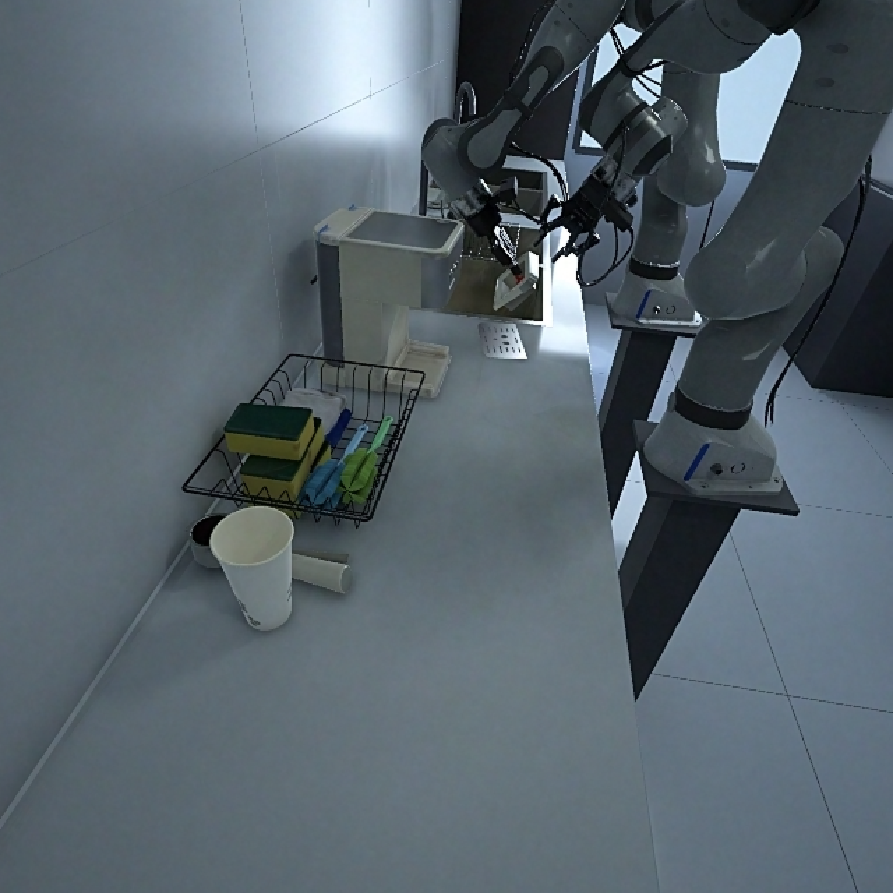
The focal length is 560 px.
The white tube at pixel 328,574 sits 69.1 centimetres from the camera.
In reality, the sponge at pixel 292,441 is 7.5 centimetres wide.
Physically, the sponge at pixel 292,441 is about 11.6 centimetres in length.
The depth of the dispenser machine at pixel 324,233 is 92.0 centimetres.
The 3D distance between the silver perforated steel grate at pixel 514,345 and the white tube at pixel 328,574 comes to 74.3 centimetres.
